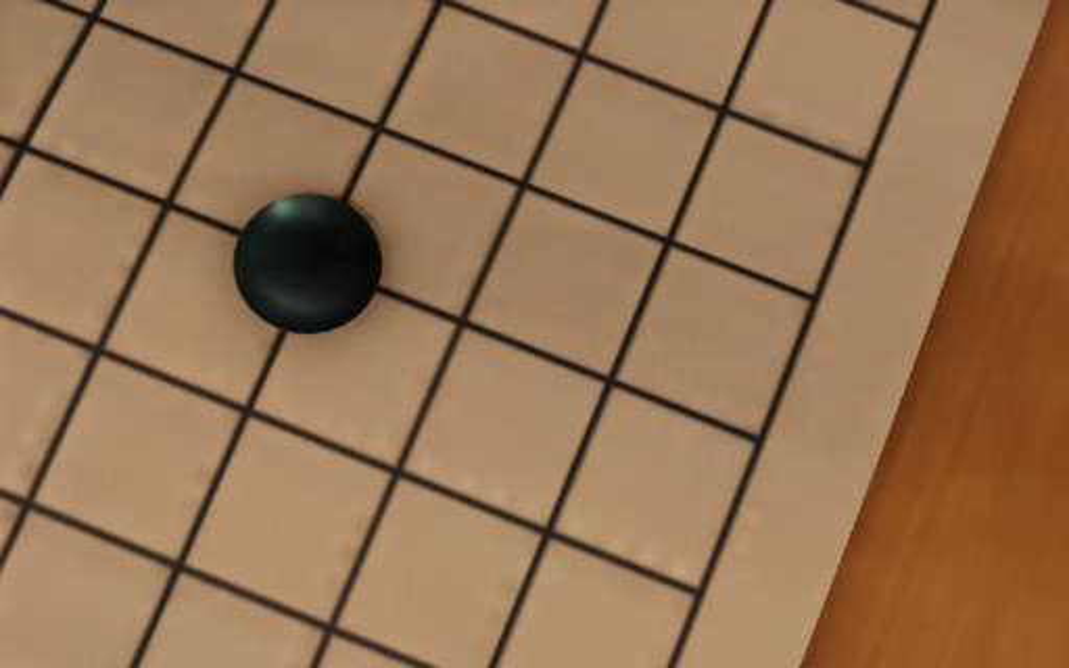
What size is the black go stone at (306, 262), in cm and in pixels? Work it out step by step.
Actual size ≈ 2.1 cm
Edge pixels: (256, 212), (359, 315)
Size in pixels = √((359 − 256)² + (315 − 212)²) = 146 px
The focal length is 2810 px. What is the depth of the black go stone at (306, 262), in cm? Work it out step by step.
Distance = focal length × actual size / size in pixels = 2810 × 2.1 / 146 = 40.4 cm
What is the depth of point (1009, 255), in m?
0.41
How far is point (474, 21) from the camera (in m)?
0.42
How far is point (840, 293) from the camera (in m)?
0.40
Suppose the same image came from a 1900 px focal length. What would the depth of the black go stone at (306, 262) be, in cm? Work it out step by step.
Distance = focal length × actual size / size in pixels = 1900 × 2.1 / 146 = 27.3 cm
